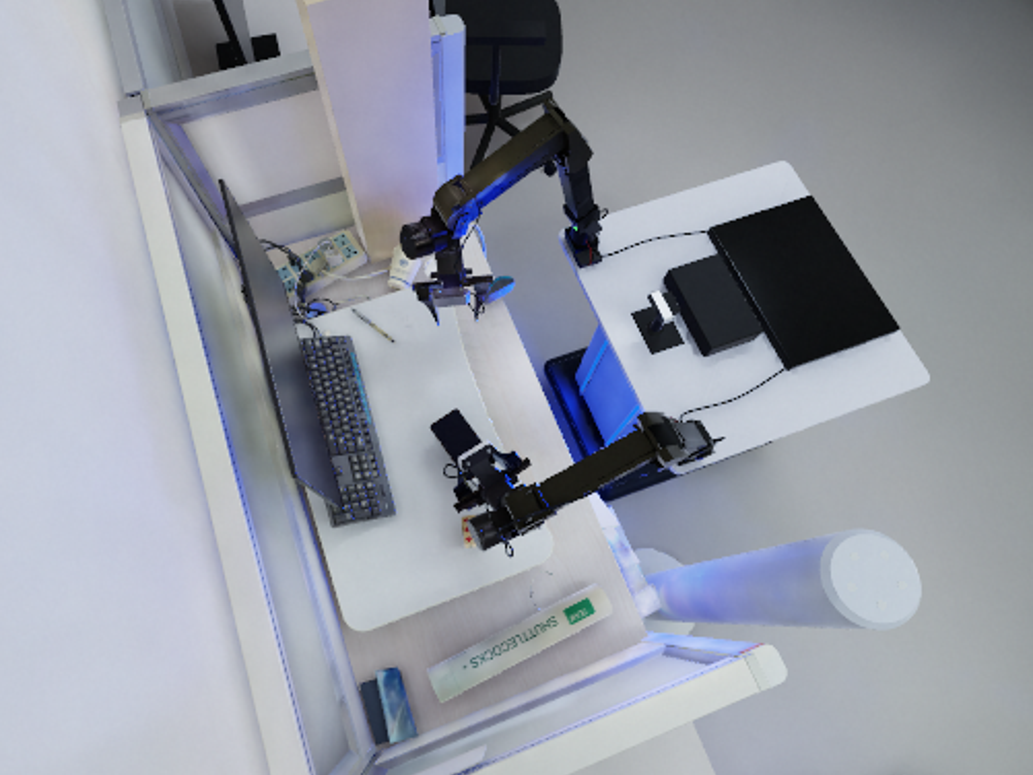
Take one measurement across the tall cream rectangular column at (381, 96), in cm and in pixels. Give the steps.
True size ≈ 20.1 cm
Edges: (326, 111), (432, 83)
Apparent size = √((432 − 326)² + (111 − 83)²) = 110 px
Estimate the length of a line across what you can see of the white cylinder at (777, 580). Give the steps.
True size ≈ 15.4 cm
Edges: (776, 546), (779, 626)
Apparent size = √((779 − 776)² + (626 − 546)²) = 80 px
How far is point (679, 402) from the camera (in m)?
1.291
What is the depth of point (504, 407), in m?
1.292
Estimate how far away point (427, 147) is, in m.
1.134
